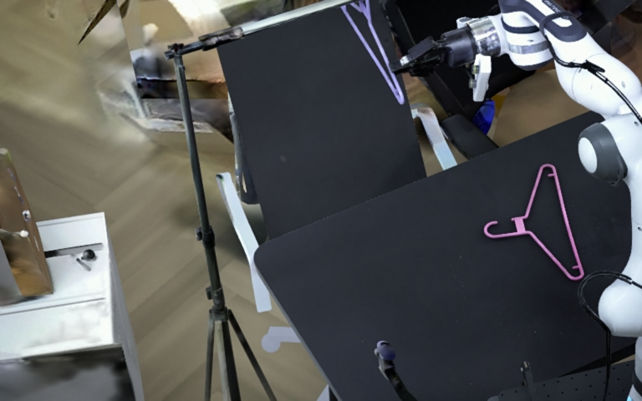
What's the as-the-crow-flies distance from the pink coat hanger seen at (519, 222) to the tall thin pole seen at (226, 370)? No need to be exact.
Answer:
Roughly 0.8 m.
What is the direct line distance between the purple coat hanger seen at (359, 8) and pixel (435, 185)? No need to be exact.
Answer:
Roughly 0.7 m.
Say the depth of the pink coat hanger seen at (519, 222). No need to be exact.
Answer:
Roughly 4.3 m.
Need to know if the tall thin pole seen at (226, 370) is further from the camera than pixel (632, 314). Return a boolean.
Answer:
True
